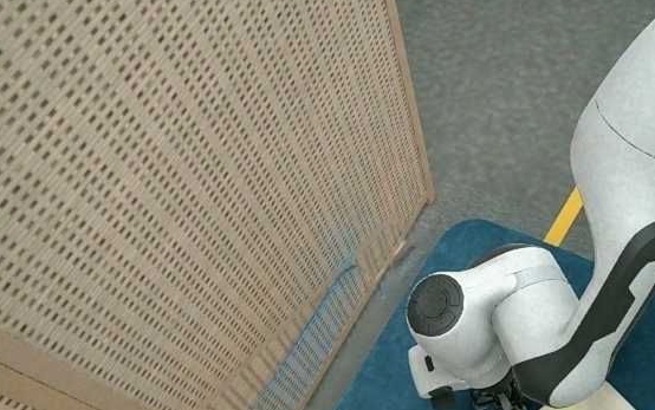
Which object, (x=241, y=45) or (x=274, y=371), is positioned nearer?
(x=241, y=45)

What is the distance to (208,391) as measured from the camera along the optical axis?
1.371m

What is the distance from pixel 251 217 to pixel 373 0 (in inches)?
20.72

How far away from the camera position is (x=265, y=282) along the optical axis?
1424 millimetres

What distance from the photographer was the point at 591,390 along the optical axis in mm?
685

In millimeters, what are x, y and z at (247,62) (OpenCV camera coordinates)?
(-130, -235, 1147)

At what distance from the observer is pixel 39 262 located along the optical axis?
908 mm

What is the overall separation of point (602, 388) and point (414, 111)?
963 millimetres

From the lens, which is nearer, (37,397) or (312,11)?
(37,397)

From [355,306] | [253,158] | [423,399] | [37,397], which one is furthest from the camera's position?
[355,306]

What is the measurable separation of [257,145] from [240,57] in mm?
177

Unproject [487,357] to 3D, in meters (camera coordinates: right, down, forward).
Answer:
(0.184, 0.175, 0.782)

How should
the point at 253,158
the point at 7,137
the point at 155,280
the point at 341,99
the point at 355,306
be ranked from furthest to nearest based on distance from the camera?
the point at 355,306
the point at 341,99
the point at 253,158
the point at 155,280
the point at 7,137

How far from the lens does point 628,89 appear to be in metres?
0.540

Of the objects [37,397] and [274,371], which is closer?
[37,397]

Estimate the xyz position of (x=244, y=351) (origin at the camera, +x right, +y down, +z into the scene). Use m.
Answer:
(-0.172, 0.303, 1.439)

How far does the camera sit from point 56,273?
3.076 ft

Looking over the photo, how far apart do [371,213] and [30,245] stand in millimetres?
1007

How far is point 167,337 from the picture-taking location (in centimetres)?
119.6

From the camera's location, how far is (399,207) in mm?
1911

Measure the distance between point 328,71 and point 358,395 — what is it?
63.6 centimetres

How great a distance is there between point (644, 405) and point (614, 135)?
57.4cm

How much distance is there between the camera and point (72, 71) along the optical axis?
860 millimetres
